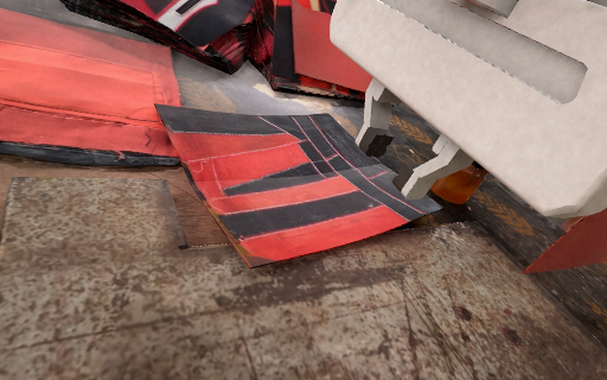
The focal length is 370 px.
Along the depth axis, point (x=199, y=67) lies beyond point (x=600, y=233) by 20.5 centimeters.
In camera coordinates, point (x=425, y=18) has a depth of 20.1 centimeters.
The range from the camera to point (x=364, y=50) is 23.5 centimeters.
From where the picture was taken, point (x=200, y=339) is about 19.9 centimeters away.
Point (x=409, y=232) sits 35.3 centimeters from the camera.
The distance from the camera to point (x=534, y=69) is 15.5 centimeters.
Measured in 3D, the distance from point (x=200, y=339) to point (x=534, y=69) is 20.7 centimeters.
